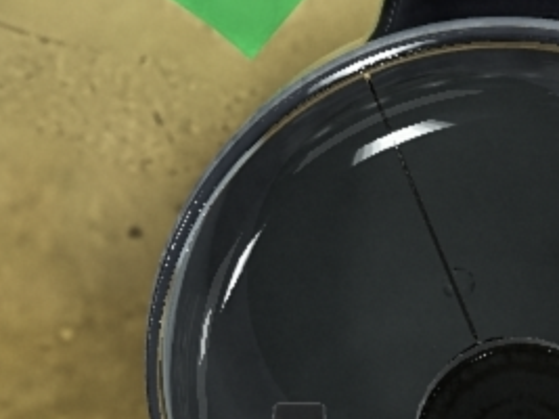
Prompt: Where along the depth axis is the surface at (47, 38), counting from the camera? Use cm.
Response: 25.1 centimetres

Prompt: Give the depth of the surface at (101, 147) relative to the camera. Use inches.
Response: 10.1 inches

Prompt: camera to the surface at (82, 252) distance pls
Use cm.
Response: 26.1 centimetres

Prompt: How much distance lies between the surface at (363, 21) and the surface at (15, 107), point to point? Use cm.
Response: 8.0 centimetres

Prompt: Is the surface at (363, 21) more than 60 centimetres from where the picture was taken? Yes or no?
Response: no

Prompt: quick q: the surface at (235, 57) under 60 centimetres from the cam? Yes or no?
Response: yes

